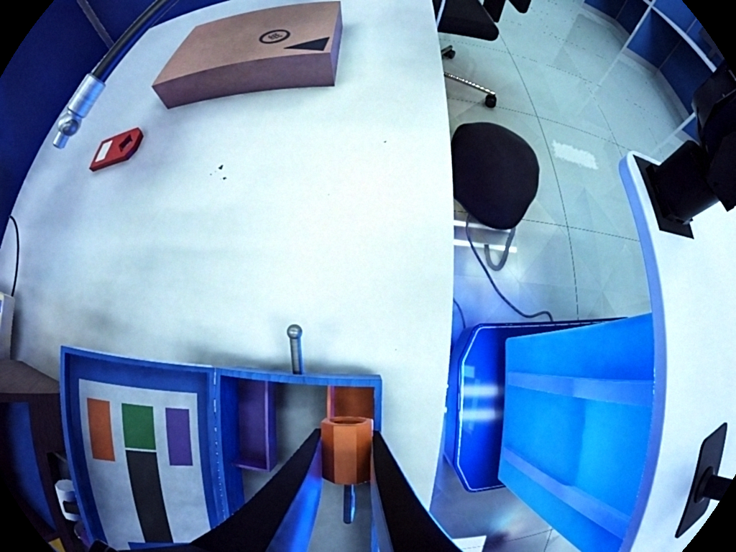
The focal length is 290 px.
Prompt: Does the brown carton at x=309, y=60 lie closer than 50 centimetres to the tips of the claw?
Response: Yep

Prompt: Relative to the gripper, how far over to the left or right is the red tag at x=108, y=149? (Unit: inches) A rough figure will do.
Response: Roughly 9 inches left.

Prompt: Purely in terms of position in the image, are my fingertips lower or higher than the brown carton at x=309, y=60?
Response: In the image, the fingertips appear lower than the brown carton at x=309, y=60.

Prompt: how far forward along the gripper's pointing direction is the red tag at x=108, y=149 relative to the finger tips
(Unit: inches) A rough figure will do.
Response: Approximately 5 inches.

